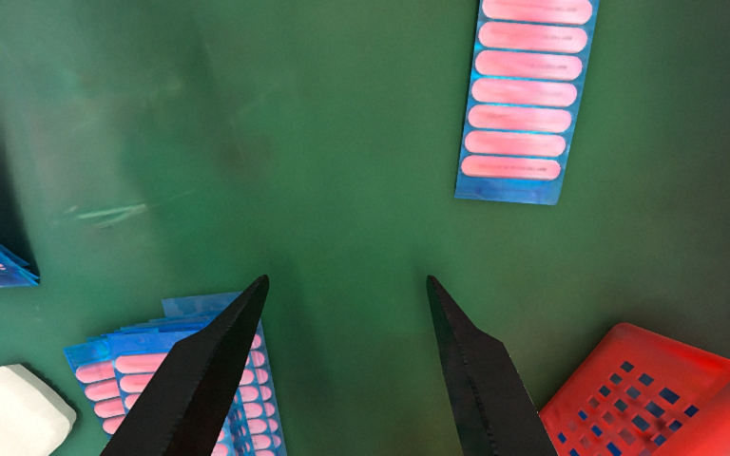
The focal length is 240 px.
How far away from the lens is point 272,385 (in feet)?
0.487

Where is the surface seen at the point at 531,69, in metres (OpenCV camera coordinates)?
(0.079, -0.075, 0.115)

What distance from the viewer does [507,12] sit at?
0.364 feet

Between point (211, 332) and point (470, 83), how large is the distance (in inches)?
5.76

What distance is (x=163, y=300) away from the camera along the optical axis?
139 mm

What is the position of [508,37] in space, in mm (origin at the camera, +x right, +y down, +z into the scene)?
(66, -88, 113)

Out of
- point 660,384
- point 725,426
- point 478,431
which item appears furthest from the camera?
point 660,384

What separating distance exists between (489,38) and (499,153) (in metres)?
0.052

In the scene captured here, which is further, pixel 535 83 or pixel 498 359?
pixel 535 83

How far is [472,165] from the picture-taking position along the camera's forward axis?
0.407ft

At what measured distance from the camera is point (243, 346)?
8.1 centimetres

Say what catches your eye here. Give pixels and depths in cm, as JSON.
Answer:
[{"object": "red plastic basket", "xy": [711, 425], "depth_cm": 8.5}]

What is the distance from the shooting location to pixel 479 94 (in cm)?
11.7

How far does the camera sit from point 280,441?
156 millimetres

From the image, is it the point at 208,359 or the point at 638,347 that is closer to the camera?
the point at 208,359

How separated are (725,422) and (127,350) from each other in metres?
0.255

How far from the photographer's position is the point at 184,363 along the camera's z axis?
0.063m

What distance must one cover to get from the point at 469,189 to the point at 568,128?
0.056 m
